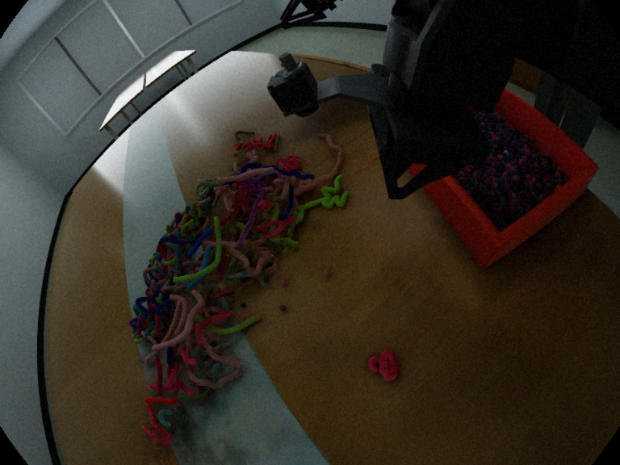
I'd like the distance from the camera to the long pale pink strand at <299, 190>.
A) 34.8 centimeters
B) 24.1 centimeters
A) 34.8 centimeters
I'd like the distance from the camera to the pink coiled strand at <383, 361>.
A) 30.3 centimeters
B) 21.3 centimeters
B) 21.3 centimeters
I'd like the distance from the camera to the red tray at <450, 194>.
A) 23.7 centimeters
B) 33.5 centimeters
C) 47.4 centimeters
A) 23.7 centimeters
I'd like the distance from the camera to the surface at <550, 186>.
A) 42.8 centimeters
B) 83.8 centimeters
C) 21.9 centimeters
C) 21.9 centimeters
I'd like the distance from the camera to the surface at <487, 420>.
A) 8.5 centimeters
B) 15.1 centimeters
B) 15.1 centimeters
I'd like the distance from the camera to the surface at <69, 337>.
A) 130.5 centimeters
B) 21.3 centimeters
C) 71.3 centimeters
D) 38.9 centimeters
D) 38.9 centimeters
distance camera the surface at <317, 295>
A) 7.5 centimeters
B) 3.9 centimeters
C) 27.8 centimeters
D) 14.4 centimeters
C) 27.8 centimeters
